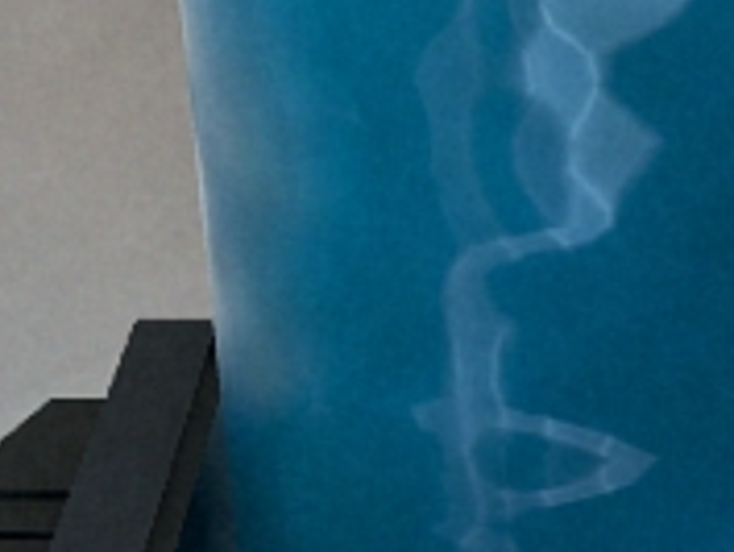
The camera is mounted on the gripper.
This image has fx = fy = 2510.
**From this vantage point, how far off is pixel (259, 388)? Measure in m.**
about 0.134 m

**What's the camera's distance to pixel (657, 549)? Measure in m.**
about 0.126 m

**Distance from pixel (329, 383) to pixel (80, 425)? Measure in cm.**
about 2.9 cm

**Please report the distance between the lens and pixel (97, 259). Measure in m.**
about 0.237 m

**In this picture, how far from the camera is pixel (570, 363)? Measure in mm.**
about 121 mm

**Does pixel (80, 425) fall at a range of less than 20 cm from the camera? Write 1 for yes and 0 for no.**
1

